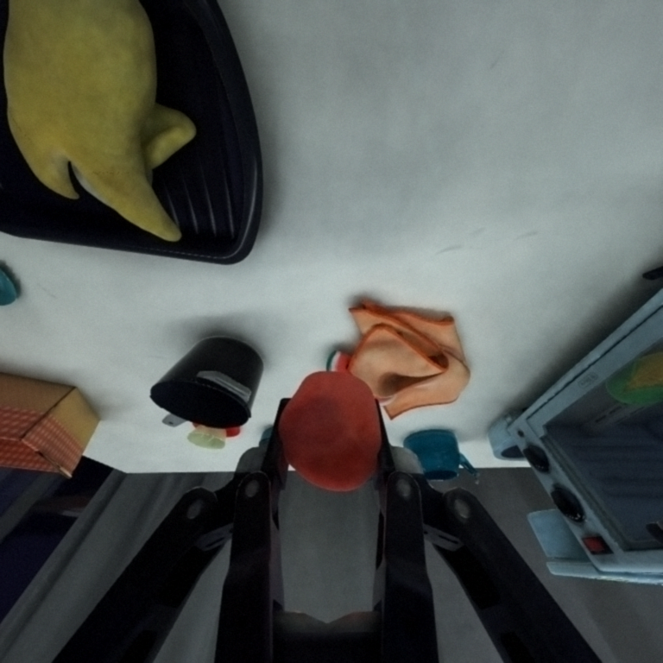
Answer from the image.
Q: How far to the side of the end effector does the banana plush toy at pixel (55, 86) lie (cm)? No need to be exact. Format: JSON Count left as positive.
A: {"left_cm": 13}
Q: Project the fingertip-to-orange cloth at pixel (391, 354) vector onto the approach axis: how long is it (cm)? No need to be exact. Format: JSON
A: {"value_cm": 13}
Q: State the distance between the gripper fingertips and the teal kettle at pixel (435, 446). (Unit: cm) No need to be exact. Format: JSON
A: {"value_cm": 43}
